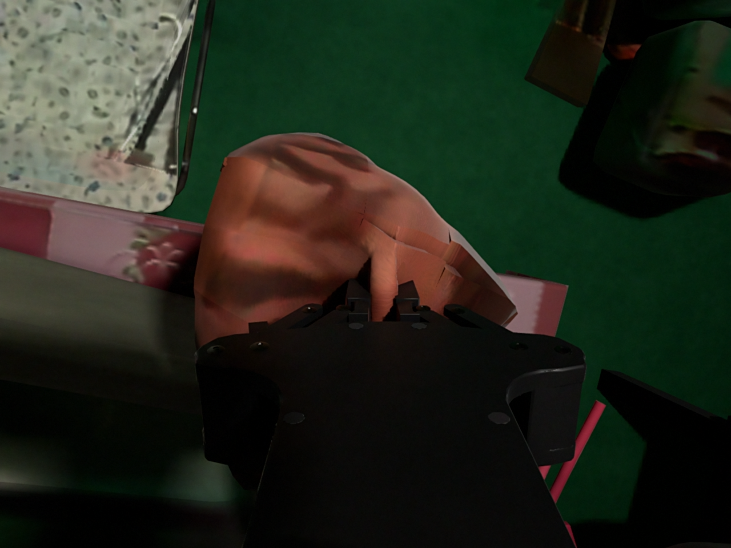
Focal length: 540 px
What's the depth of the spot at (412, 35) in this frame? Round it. 128cm
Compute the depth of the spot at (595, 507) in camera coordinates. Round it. 156cm
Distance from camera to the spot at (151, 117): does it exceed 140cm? No
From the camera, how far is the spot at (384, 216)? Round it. 18cm
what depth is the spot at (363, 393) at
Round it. 10cm
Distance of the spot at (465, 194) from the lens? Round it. 136cm
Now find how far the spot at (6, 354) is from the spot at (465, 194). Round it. 121cm
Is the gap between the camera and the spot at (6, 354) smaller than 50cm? Yes
